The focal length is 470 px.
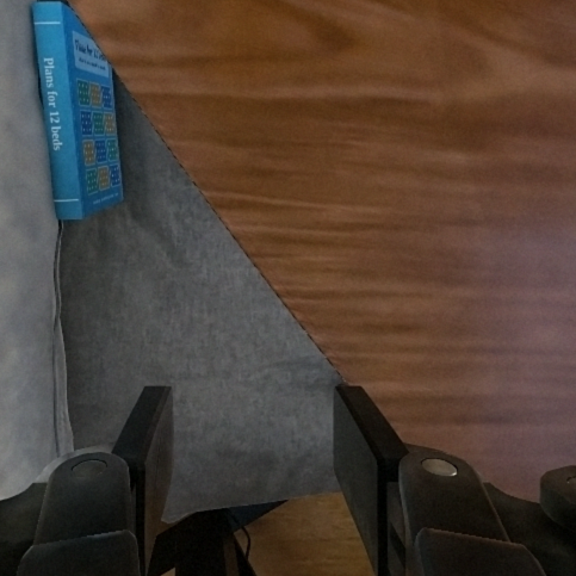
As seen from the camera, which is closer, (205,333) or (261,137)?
(261,137)

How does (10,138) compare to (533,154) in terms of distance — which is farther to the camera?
(10,138)

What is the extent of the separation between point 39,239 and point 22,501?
1.605ft

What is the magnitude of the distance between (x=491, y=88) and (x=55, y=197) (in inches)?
18.21

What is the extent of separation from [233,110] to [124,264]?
51.5 cm

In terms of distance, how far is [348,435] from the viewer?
10.8cm

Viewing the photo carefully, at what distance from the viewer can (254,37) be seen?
0.18m

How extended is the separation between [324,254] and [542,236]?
0.331 ft

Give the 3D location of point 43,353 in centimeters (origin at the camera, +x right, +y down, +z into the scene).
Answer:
(-27.5, 7.2, 51.2)

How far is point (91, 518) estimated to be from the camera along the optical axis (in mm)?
62

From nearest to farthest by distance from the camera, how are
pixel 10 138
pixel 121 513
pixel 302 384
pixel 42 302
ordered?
pixel 121 513
pixel 10 138
pixel 42 302
pixel 302 384

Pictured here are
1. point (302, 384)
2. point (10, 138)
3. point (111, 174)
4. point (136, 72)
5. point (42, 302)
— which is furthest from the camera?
point (302, 384)

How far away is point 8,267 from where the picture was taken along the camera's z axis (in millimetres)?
462

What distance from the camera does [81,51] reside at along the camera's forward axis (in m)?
0.50

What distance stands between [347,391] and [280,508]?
51.71 inches

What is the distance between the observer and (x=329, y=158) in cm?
19.4

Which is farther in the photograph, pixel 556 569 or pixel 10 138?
pixel 10 138

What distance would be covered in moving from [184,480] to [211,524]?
1.212ft

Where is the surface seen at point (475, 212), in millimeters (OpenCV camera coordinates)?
(80, -34, 214)

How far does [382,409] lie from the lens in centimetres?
21.1

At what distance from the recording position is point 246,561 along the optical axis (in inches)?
45.24

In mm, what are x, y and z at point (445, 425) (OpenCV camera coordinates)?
(65, 56, 219)

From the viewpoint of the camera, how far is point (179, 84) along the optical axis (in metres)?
0.17
